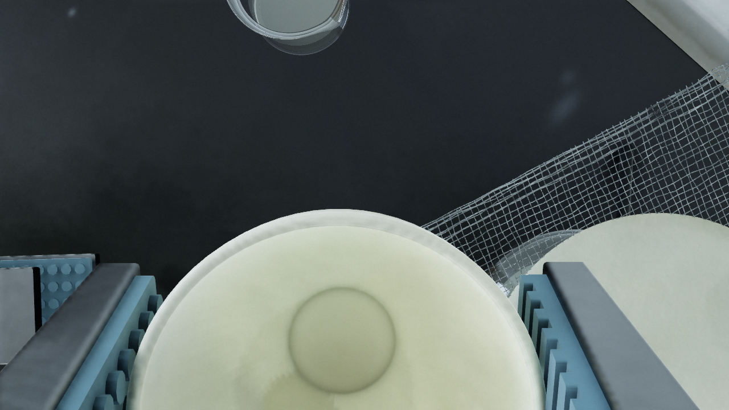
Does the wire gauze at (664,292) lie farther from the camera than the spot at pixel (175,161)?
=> No.
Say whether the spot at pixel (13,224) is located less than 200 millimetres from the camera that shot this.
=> No.
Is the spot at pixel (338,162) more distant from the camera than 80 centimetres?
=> No.
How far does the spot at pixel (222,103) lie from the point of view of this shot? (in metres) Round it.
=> 0.40 metres.
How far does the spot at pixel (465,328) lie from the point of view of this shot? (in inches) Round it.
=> 4 inches or so.
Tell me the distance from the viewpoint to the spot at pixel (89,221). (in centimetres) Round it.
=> The spot at pixel (89,221) sits about 40 centimetres away.
